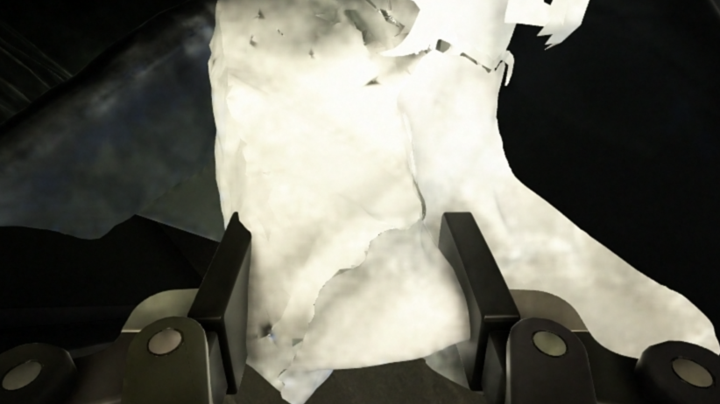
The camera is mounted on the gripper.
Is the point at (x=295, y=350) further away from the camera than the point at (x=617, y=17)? No.
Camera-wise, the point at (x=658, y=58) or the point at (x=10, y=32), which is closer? The point at (x=658, y=58).
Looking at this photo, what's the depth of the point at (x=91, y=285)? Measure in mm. ~376 mm.
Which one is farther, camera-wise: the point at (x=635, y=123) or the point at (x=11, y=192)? The point at (x=635, y=123).
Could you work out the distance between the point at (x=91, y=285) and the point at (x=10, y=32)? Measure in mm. ~312 mm.
